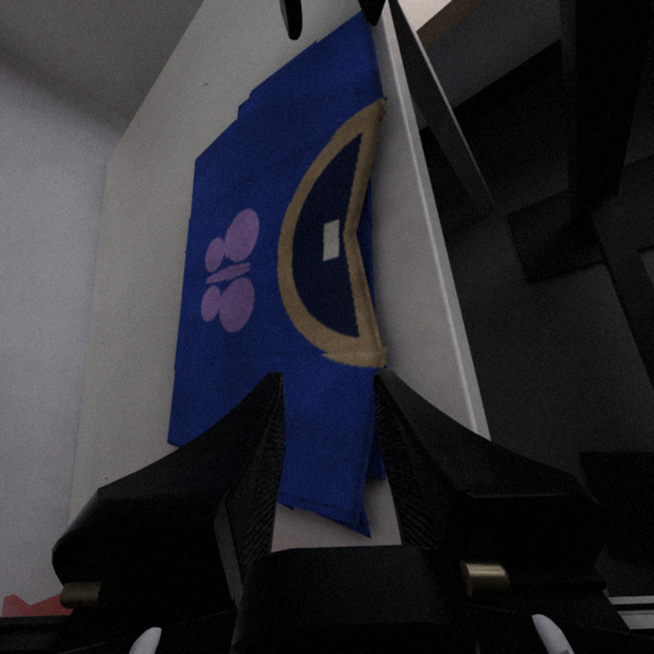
From the fingertips, the distance to the spot at pixel column 359, row 302 comes to 62 millimetres.
From the fingertips, the distance to the spot at pixel column 139, row 324 comes to 357 millimetres.
From the fingertips, the distance to the spot at pixel column 286, row 0 comes to 172 millimetres.
